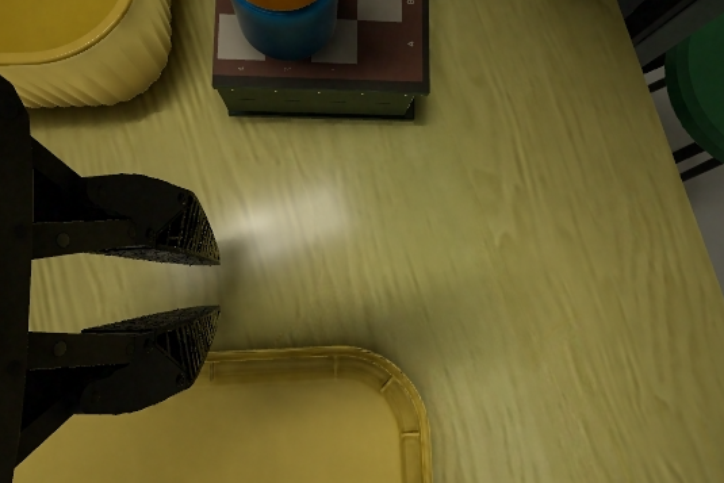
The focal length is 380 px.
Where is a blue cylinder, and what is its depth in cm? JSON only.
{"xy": [278, 34], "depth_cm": 18.5}
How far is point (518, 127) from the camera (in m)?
0.256
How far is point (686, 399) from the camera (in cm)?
24.6
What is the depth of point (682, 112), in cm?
59.7
